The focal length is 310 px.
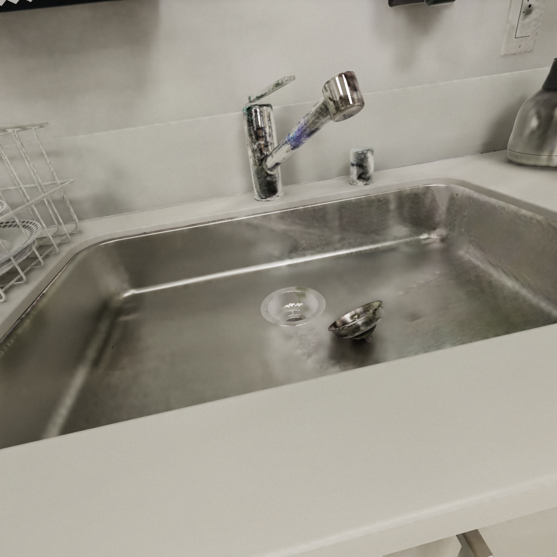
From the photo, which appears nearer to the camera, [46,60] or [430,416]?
[430,416]

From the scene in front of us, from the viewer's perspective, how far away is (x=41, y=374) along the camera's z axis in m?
0.384

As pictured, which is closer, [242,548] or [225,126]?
[242,548]

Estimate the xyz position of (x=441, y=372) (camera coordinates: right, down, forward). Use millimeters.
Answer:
(118, 68, 227)

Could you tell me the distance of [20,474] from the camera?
0.199m

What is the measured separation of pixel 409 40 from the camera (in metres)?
0.606

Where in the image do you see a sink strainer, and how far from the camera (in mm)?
(364, 324), 411 mm

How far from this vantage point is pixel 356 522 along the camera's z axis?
157 millimetres

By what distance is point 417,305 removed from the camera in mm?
506

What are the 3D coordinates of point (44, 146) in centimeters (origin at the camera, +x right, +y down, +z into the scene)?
(-42.9, -24.2, 57.5)

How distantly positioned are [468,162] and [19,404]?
86.9cm

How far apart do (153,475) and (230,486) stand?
49 mm

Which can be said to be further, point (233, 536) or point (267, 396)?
point (267, 396)

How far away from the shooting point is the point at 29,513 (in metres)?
0.179

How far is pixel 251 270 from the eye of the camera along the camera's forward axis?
651mm

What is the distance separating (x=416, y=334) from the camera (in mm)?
451

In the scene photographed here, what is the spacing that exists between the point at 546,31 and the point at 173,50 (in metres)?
0.745

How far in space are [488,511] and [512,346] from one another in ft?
0.402

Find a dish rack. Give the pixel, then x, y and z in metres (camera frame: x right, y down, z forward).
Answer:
(16,127), at (-0.363, -0.209, 0.433)
